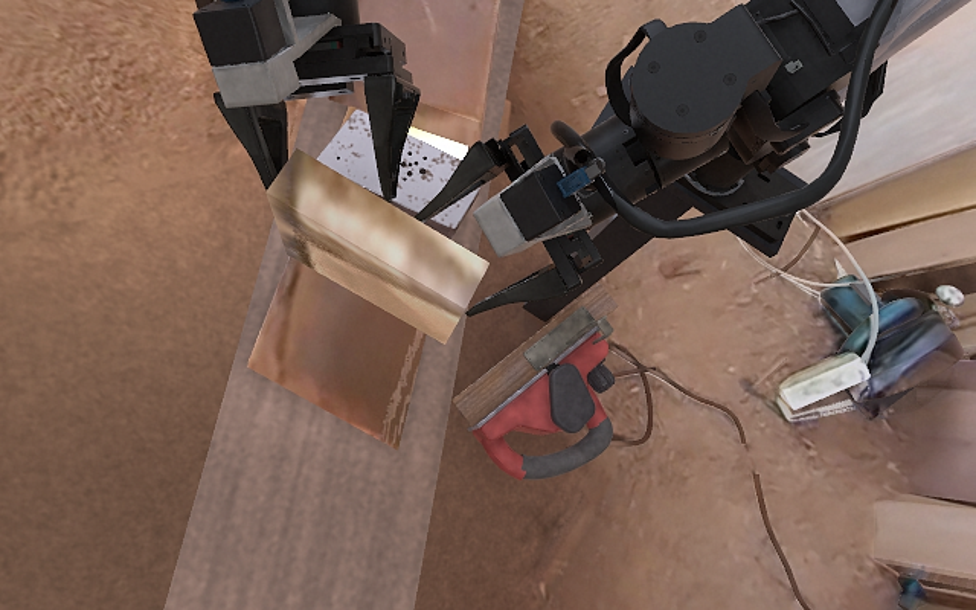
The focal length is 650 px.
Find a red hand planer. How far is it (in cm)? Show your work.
Position in the image: (555, 391)
Opposite edges: (523, 343), (606, 447)
Span in the image = sqrt((606 - 523)^2 + (447 - 343)^2) = 133 px
Actual span: about 21.9 cm
Depth = focal length * actual span / span in the image = 650 * 21.9 / 133 = 107.0 cm
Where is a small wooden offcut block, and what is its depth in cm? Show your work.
Position in the image: (444, 272)
Opposite edges: (269, 187), (466, 305)
Span in the image = sqrt((466 - 269)^2 + (305 - 187)^2) = 230 px
Actual span: about 13.6 cm
Depth = focal length * actual span / span in the image = 650 * 13.6 / 230 = 38.4 cm
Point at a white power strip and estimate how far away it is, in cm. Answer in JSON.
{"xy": [842, 369], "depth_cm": 119.8}
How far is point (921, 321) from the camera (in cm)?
124.1
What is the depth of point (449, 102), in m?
0.571
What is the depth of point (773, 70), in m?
0.334
